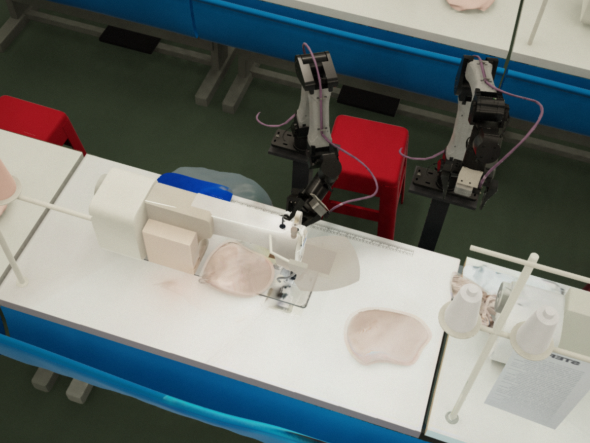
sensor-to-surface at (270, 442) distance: 2.01 meters
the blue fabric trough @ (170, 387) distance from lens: 2.15 meters
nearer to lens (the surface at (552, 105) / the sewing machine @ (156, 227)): The sewing machine @ (156, 227)
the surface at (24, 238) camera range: 2.19 meters
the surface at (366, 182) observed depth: 2.78 meters
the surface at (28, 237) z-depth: 2.20 meters
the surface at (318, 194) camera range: 2.10 meters
